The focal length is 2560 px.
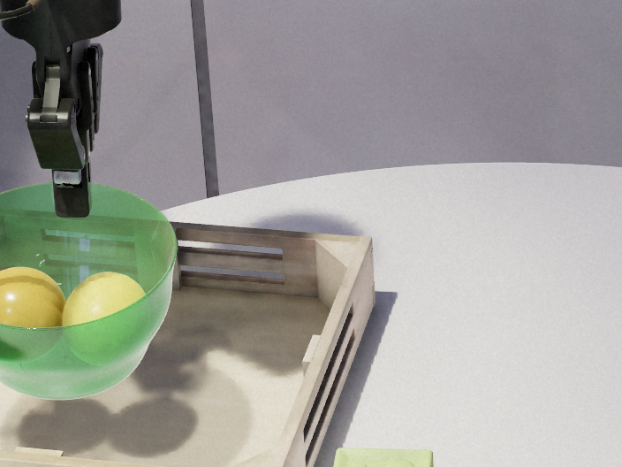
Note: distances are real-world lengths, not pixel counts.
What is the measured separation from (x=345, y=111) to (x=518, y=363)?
819 millimetres

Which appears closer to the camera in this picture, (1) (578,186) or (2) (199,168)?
(1) (578,186)

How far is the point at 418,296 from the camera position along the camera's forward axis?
70.01 inches

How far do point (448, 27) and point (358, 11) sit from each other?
0.09m

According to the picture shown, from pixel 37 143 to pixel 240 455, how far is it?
0.785 feet

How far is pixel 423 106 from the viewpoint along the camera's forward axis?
97.08 inches

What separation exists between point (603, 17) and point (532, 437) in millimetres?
817

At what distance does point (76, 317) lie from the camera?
1.57 m

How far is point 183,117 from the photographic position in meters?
2.54

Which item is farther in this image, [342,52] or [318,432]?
[342,52]

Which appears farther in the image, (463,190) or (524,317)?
(463,190)

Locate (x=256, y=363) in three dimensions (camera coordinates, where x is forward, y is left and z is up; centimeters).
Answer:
(171.0, 3.6, -8.6)

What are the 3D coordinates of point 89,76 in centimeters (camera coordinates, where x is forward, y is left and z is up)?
(157.8, 13.6, 9.7)

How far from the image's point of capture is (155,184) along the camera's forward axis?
8.493ft

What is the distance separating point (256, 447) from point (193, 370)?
0.10m

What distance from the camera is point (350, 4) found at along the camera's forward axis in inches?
95.50

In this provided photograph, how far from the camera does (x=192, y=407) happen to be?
1.67 meters

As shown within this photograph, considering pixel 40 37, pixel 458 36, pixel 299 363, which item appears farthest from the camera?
pixel 458 36

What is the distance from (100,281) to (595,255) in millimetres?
404

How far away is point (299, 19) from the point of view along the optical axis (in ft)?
8.03

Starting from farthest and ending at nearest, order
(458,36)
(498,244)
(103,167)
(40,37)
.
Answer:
(103,167), (458,36), (498,244), (40,37)

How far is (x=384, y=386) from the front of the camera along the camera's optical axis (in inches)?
66.53

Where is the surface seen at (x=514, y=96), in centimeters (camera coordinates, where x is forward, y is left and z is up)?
(243.6, -19.4, 13.0)
